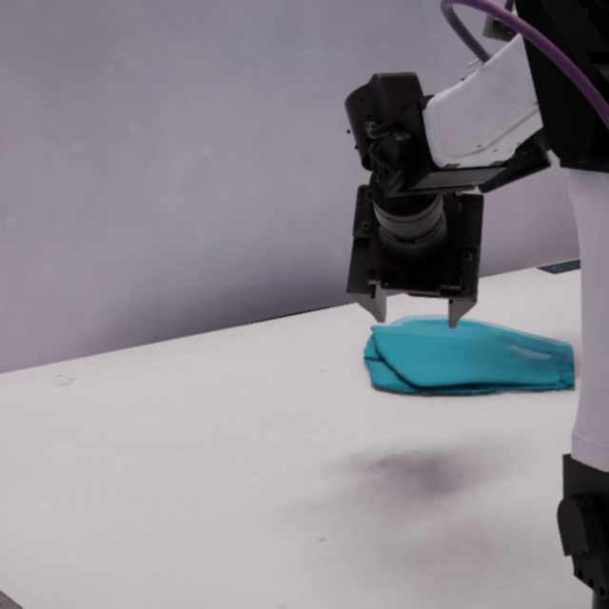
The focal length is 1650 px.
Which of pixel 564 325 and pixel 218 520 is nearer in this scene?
pixel 218 520

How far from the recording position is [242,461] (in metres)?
1.48

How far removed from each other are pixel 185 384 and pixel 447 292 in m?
0.36

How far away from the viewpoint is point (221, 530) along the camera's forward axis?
133.8 cm

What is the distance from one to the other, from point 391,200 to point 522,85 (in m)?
0.22

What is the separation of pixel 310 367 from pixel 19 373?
301 mm

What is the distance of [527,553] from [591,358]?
28.6 centimetres

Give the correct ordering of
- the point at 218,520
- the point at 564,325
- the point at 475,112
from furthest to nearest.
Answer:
the point at 564,325 > the point at 218,520 > the point at 475,112

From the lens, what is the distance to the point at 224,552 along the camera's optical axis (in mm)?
1299

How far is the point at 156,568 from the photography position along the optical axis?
1.27 meters

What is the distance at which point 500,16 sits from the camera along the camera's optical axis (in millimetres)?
996

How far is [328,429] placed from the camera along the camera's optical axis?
5.118 feet

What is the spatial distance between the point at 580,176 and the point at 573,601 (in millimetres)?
355

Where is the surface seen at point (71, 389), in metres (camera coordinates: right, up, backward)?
(-0.232, -0.085, -1.646)

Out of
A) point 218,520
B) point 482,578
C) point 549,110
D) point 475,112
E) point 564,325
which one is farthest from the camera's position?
point 564,325

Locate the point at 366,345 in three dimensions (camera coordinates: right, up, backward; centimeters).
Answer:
(6.7, -4.5, -178.7)

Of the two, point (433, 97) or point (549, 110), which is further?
point (433, 97)

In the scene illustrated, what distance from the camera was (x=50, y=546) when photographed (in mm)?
1300

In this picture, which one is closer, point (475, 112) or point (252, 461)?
point (475, 112)

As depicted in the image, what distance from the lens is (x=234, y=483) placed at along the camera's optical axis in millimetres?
1430

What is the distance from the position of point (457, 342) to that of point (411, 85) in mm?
477

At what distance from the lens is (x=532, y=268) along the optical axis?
2127 millimetres

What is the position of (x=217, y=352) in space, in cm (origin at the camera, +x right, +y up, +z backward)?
(-9.3, -5.1, -176.9)
